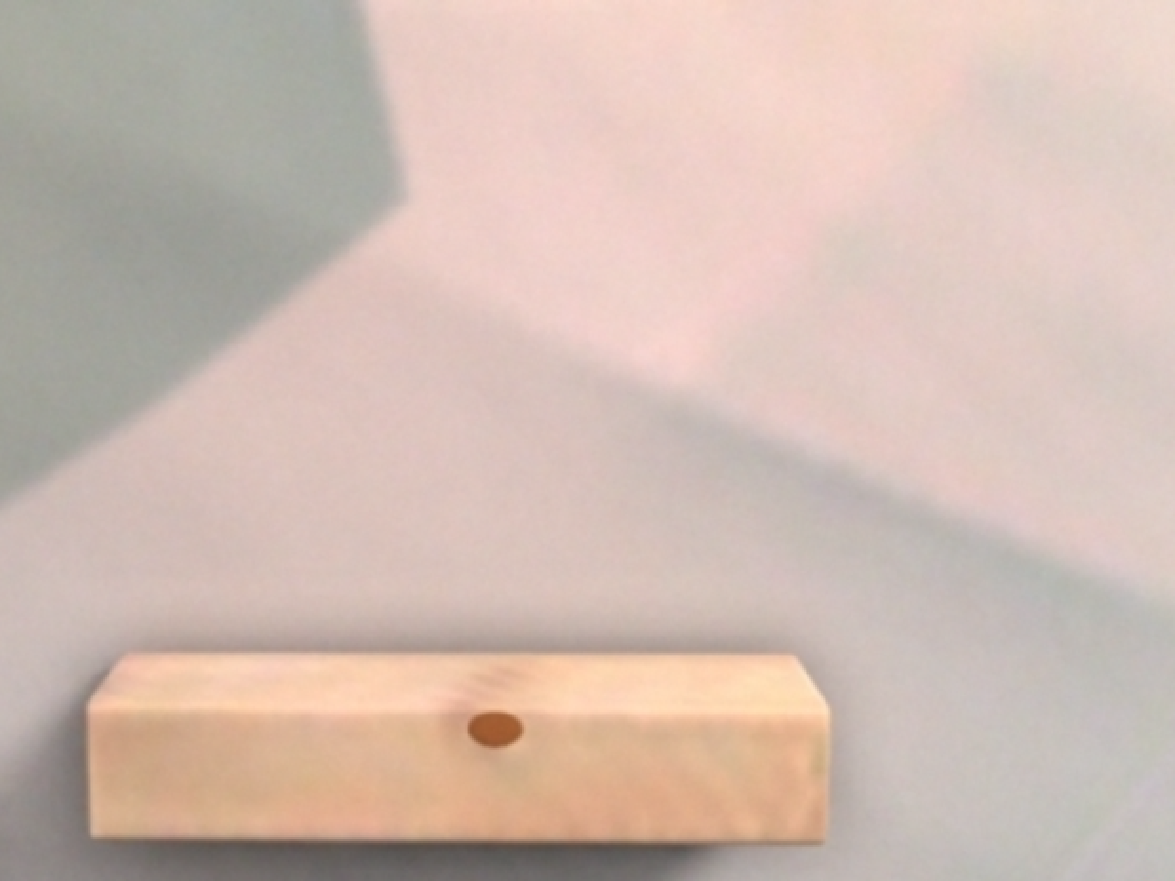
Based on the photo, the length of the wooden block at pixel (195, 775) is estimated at 75 millimeters.
